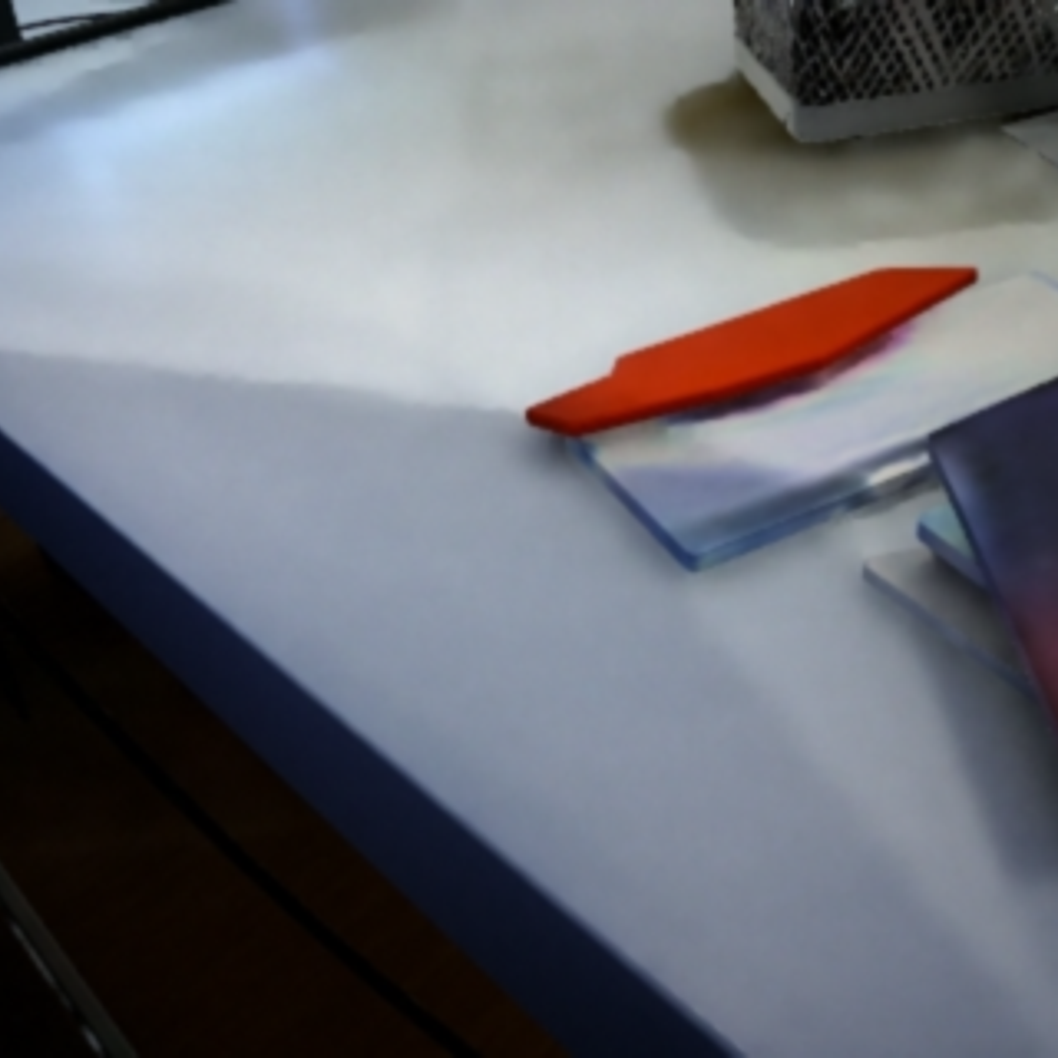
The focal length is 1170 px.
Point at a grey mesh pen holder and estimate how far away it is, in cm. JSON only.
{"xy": [937, 97], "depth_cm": 26.4}
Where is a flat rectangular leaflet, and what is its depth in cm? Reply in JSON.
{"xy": [943, 527], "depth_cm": 15.0}
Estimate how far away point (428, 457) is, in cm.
19.7
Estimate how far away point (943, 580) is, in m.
0.15
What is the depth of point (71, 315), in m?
0.26
